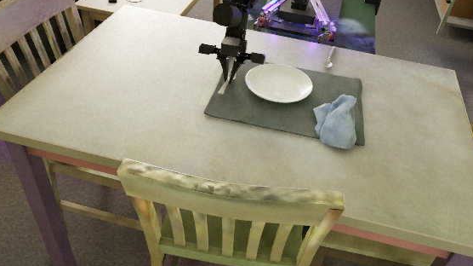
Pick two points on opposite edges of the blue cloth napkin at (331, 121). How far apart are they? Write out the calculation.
Real size ≈ 9.6 cm
Edge pixels: (317, 121), (354, 121)
Apparent size = 354 − 317 = 37 px
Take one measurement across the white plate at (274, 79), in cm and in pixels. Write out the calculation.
Real size ≈ 19.7 cm
Edge pixels: (246, 83), (312, 83)
Apparent size = 312 − 246 = 66 px
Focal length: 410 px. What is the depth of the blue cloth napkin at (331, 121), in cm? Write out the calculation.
Distance from the camera = focal length × real size / apparent size = 410 × 9.6 / 37 = 106.4 cm
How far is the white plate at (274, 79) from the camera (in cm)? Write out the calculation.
Distance from the camera = focal length × real size / apparent size = 410 × 19.7 / 66 = 122.4 cm
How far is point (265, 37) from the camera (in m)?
1.464
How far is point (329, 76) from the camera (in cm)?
129.9
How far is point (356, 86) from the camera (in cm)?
126.1
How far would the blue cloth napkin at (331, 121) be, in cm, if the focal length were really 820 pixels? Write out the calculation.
Distance from the camera = focal length × real size / apparent size = 820 × 9.6 / 37 = 212.8 cm
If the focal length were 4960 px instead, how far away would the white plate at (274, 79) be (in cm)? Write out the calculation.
Distance from the camera = focal length × real size / apparent size = 4960 × 19.7 / 66 = 1480.5 cm
